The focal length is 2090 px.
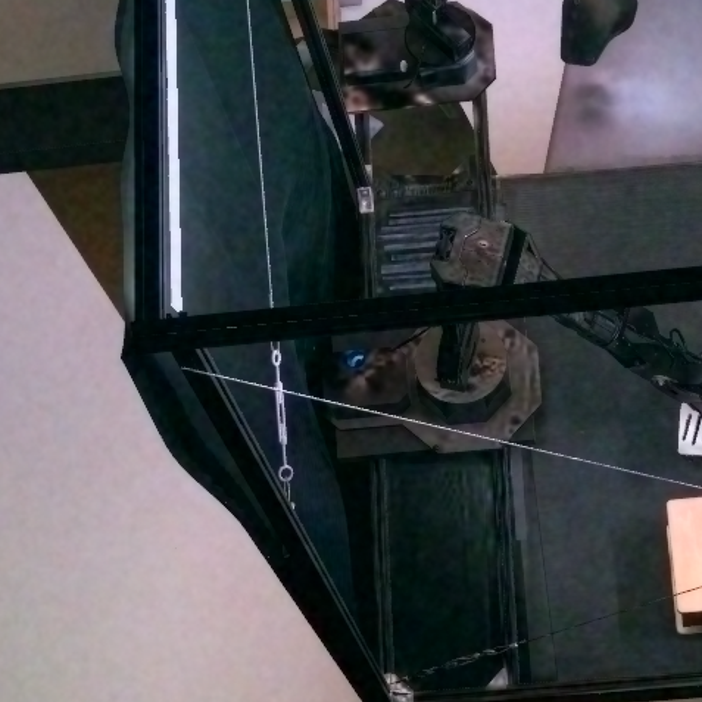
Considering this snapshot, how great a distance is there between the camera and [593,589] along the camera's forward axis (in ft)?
9.051

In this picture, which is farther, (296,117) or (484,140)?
(484,140)

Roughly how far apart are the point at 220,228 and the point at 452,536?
89.5 cm

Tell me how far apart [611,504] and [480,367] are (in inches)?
10.11

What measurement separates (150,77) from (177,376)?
0.250 metres

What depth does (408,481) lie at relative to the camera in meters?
2.857

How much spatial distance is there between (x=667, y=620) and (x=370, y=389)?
19.72 inches

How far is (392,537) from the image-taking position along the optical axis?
283.0cm

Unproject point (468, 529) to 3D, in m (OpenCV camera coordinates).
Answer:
(0.159, 0.241, 2.818)

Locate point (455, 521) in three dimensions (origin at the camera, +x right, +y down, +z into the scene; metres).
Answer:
(0.142, 0.231, 2.825)

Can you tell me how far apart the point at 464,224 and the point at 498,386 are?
0.377 m

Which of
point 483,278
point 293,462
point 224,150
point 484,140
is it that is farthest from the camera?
point 484,140

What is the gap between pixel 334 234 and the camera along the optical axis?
300.8cm

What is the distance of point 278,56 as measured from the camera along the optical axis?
2.408 m

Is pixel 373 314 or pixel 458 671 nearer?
pixel 373 314

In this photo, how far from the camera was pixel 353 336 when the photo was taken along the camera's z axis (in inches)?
114.56

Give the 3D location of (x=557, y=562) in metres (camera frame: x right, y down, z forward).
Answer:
(0.275, 0.283, 2.780)

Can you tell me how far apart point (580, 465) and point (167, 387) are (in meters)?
1.223

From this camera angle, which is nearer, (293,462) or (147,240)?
(147,240)

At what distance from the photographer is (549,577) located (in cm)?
277.4

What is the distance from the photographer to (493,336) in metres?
2.793

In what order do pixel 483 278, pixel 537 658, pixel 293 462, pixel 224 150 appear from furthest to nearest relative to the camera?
pixel 537 658 → pixel 483 278 → pixel 293 462 → pixel 224 150

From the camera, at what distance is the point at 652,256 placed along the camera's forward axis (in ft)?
9.597
